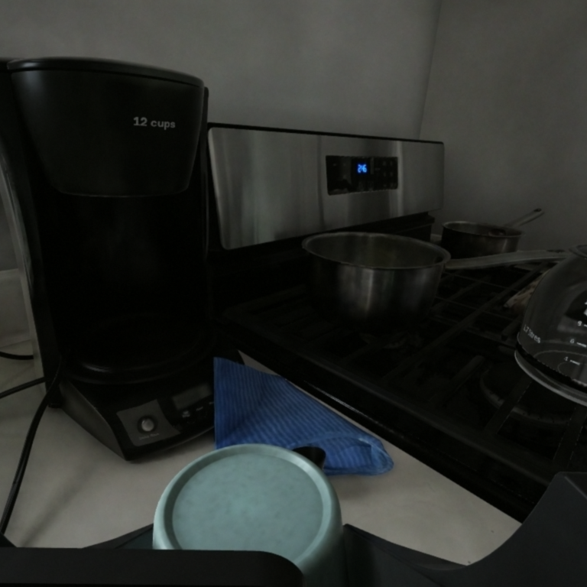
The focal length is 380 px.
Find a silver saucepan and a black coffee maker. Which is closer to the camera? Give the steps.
Silver saucepan: pixel (381, 272), depth ≈ 43.7 cm
Black coffee maker: pixel (74, 128), depth ≈ 28.0 cm
Comparison: 28.0 < 43.7
Closer to the camera: black coffee maker
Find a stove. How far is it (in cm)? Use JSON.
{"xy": [364, 380], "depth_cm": 39.3}
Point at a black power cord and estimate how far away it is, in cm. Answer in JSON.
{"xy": [47, 395], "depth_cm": 33.1}
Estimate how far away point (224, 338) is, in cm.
44.2
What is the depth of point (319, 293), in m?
0.490
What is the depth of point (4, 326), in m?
0.501
